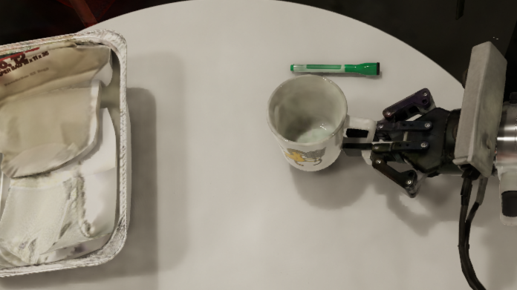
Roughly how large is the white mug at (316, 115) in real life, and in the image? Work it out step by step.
True size ≈ 11.0 cm
Edges: (296, 76), (338, 155)
Size in the image = √((338 - 296)² + (155 - 76)²) = 89 px
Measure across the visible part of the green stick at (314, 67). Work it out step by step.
True size ≈ 7.5 cm
Edges: (290, 67), (344, 68)
Size in the image = √((344 - 290)² + (68 - 67)²) = 54 px
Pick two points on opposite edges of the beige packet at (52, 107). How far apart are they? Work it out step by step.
True size ≈ 16.2 cm
Edges: (47, 45), (57, 169)
Size in the image = √((57 - 47)² + (169 - 45)²) = 124 px
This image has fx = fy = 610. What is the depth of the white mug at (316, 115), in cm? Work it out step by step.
Depth = focal length · true size / size in the image = 610 · 11.0 / 89 = 75.4 cm
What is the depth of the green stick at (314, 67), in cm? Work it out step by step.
Depth = focal length · true size / size in the image = 610 · 7.5 / 54 = 84.7 cm
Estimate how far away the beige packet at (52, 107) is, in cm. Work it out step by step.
Depth = focal length · true size / size in the image = 610 · 16.2 / 124 = 79.7 cm
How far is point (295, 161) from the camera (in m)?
0.74
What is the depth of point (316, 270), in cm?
74.2
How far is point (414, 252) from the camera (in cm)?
73.4
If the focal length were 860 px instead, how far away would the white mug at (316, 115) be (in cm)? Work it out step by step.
Depth = focal length · true size / size in the image = 860 · 11.0 / 89 = 106.3 cm
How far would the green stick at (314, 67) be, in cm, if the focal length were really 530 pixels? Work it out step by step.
Depth = focal length · true size / size in the image = 530 · 7.5 / 54 = 73.6 cm
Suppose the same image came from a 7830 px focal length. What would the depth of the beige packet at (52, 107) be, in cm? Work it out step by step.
Depth = focal length · true size / size in the image = 7830 · 16.2 / 124 = 1023.0 cm
